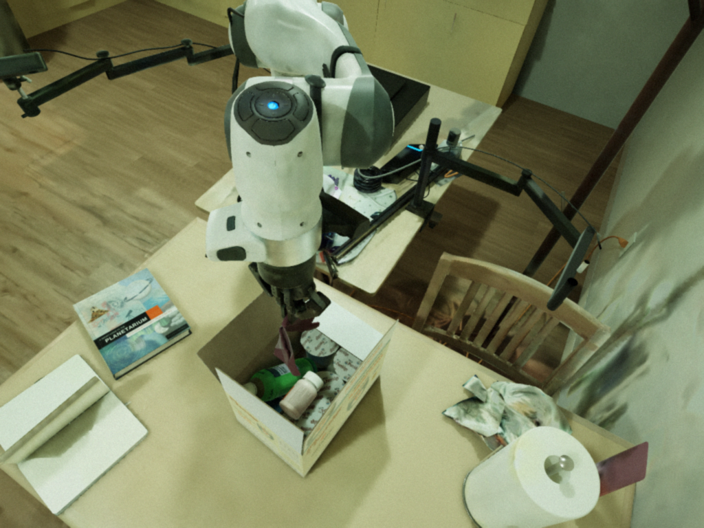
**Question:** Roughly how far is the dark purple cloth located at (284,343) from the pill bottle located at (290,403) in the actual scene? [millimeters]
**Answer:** The distance separating the dark purple cloth located at (284,343) and the pill bottle located at (290,403) is roughly 226 mm.

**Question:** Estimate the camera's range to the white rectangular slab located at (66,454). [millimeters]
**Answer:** The white rectangular slab located at (66,454) has a depth from the camera of 880 mm.

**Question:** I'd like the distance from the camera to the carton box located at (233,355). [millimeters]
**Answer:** Seen from the camera, the carton box located at (233,355) lies at a depth of 821 mm.

